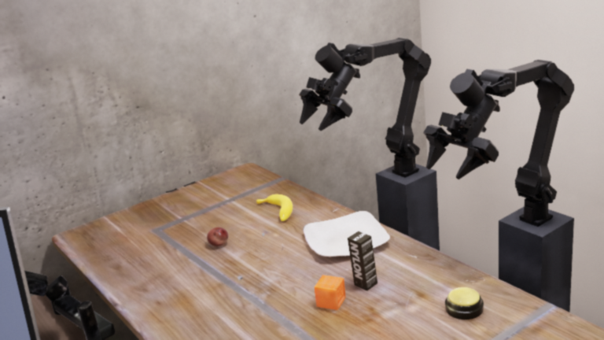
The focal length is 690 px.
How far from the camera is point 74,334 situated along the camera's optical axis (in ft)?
6.36

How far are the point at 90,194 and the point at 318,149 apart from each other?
0.90 metres

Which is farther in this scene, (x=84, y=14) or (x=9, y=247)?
(x=84, y=14)

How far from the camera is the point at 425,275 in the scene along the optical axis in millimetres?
1697

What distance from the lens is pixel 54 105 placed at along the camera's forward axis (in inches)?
80.57

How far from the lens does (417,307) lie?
5.183 ft

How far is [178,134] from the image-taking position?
2.31 m

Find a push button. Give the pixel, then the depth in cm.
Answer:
[473, 304], 151.3 cm

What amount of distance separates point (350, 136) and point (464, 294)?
1309mm

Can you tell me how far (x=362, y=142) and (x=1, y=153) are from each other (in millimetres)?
1384

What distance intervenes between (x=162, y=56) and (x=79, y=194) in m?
0.51

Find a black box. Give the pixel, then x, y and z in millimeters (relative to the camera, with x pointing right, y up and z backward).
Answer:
[362, 259], at (144, -211, -1632)

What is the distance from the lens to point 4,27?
191.1cm

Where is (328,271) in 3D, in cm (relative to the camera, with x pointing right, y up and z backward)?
(6.7, -25.9, -176.1)

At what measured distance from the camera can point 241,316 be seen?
1.62 m

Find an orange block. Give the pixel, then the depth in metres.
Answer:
(332,299), 1.599 metres

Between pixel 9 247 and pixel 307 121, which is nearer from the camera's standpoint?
pixel 9 247

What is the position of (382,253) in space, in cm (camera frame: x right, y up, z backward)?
(21.1, -21.8, -181.6)

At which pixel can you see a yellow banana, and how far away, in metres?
(286, 203), 2.077 metres

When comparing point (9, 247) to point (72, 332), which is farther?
point (72, 332)

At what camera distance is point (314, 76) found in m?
2.58
